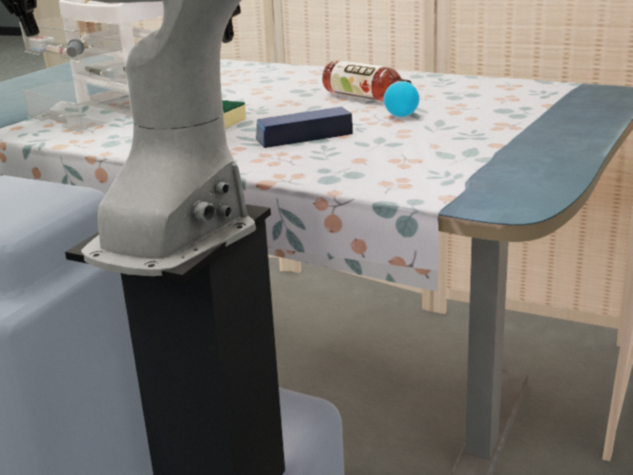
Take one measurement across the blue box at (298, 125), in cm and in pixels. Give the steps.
True size ≈ 16.4 cm
Edge pixels: (255, 132), (352, 117)
Size in pixels = √((352 − 255)² + (132 − 117)²) = 98 px
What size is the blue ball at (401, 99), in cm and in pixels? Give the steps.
True size ≈ 6.1 cm
Edge pixels: (383, 99), (419, 99)
Size in pixels = 419 − 383 = 36 px
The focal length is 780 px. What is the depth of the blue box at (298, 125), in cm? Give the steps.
Depth = focal length × true size ÷ size in pixels = 780 × 16.4 ÷ 98 = 130.5 cm
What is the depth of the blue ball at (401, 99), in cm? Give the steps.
Depth = focal length × true size ÷ size in pixels = 780 × 6.1 ÷ 36 = 132.2 cm
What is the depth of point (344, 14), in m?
2.002
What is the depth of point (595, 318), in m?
1.946
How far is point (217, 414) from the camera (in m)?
1.015
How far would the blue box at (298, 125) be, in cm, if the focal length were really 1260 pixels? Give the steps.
Depth = focal length × true size ÷ size in pixels = 1260 × 16.4 ÷ 98 = 210.9 cm
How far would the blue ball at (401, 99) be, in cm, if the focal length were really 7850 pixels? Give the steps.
Depth = focal length × true size ÷ size in pixels = 7850 × 6.1 ÷ 36 = 1330.1 cm
